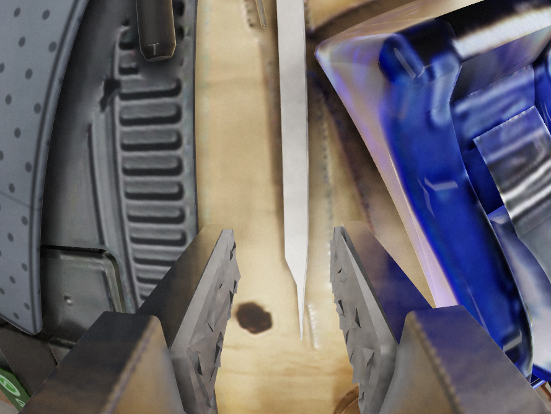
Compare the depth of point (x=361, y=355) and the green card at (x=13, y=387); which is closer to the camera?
Point (x=361, y=355) is closest.

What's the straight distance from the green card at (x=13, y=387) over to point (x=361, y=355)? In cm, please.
Best guess: 17.6 cm.

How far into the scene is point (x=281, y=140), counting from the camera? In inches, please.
Around 3.1 in.

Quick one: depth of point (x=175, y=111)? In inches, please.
2.8 in, roughly.

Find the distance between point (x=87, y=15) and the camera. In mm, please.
Maybe 63 mm.

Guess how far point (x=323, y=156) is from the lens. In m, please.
It's roughly 0.078 m from the lens.

